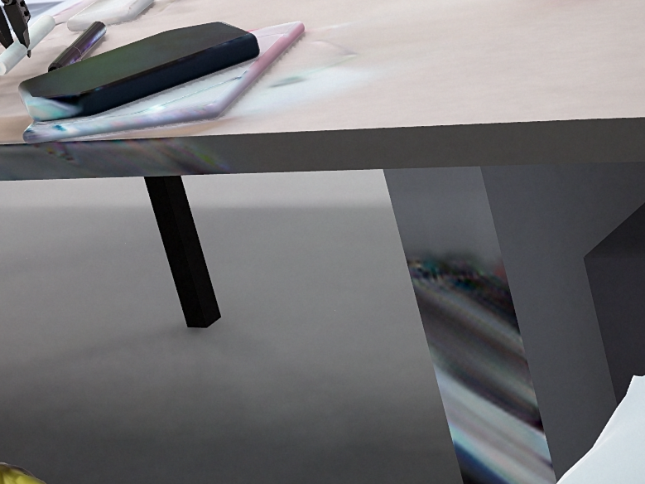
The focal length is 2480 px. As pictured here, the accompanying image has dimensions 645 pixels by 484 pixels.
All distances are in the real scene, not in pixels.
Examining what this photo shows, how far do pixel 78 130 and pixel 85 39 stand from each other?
26.3 centimetres

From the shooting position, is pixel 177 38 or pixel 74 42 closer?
pixel 177 38

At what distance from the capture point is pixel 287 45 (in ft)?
6.742

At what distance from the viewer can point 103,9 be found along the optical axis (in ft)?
7.537

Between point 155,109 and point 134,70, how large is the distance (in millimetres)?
56

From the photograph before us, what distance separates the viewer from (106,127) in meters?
1.953

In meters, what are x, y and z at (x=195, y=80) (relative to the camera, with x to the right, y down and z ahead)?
(-0.102, -0.130, 1.994)

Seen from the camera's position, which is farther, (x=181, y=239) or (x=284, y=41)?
(x=181, y=239)

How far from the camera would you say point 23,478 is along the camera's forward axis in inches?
87.82

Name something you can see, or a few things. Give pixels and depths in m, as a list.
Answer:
- dark marker (95, 33): 2.230 m
- black phone (199, 47): 2.002 m
- white slab (109, 11): 2.289 m
- white tube (40, 31): 2.222 m

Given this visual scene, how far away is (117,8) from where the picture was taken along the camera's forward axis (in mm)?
2289

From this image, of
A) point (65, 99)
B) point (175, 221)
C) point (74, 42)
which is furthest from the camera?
point (175, 221)

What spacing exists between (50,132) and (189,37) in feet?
0.494

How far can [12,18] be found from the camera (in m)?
2.161

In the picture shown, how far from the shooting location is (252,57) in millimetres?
2006

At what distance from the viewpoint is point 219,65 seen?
199.6 centimetres

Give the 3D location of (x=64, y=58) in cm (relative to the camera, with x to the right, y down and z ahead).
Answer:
(-22.5, -16.0, 215.5)

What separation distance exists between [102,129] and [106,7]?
0.370 meters
